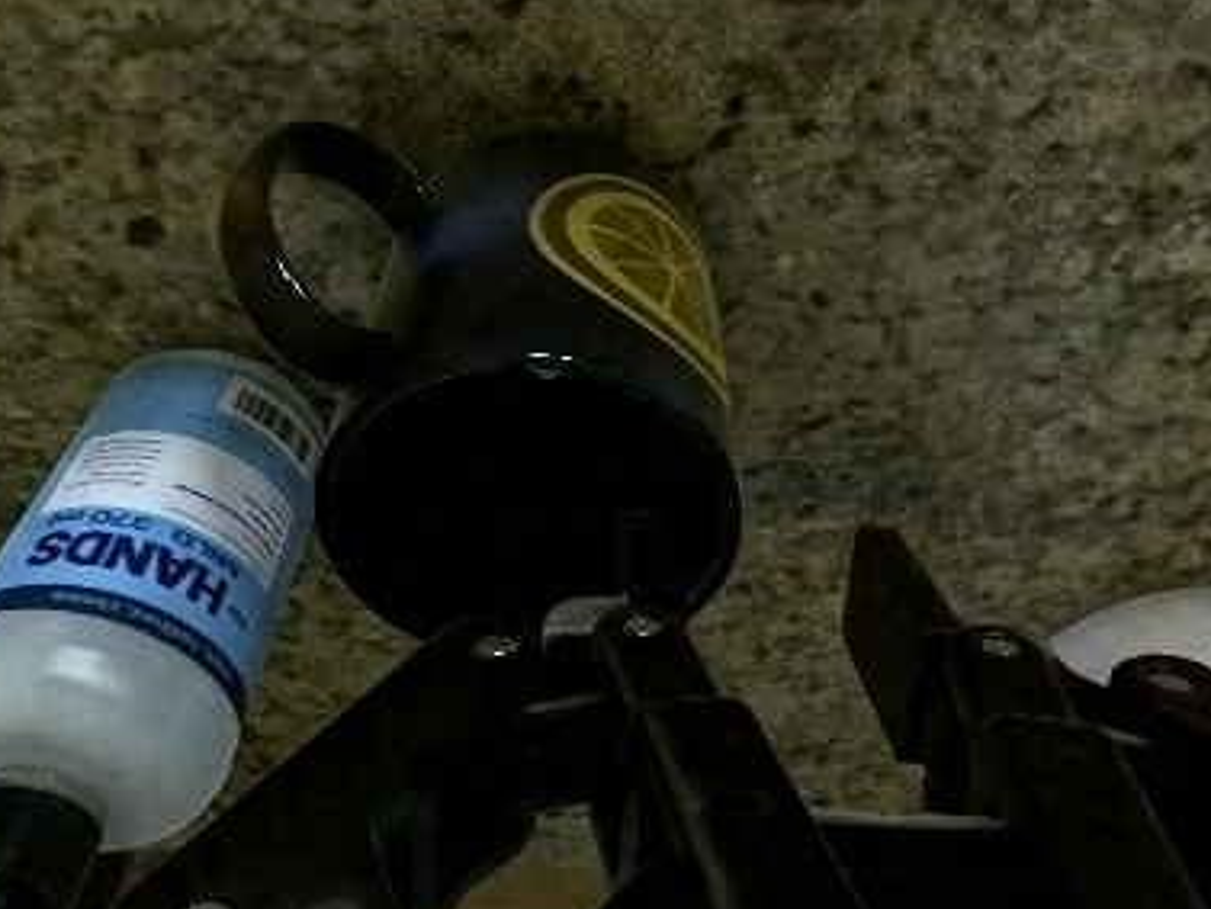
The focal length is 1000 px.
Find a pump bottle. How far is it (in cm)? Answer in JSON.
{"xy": [110, 679], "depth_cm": 20.0}
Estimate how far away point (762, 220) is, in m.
0.259
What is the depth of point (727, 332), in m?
0.280
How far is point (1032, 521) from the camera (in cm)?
32.2
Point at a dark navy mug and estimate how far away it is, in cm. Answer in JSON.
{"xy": [448, 361], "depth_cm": 17.0}
